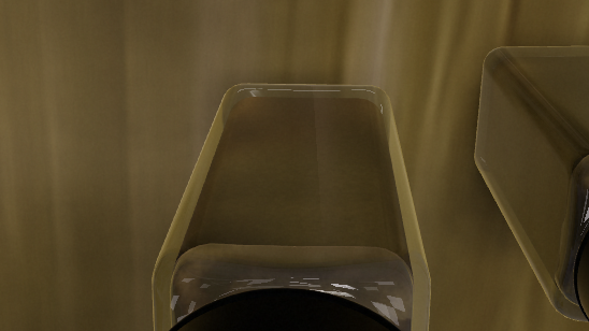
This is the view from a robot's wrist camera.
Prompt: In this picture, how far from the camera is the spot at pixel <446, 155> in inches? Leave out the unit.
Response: 9.5

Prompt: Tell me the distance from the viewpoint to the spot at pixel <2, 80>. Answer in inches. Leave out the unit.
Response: 9.1

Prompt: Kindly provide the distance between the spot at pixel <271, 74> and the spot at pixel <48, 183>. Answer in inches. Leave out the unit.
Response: 3.3

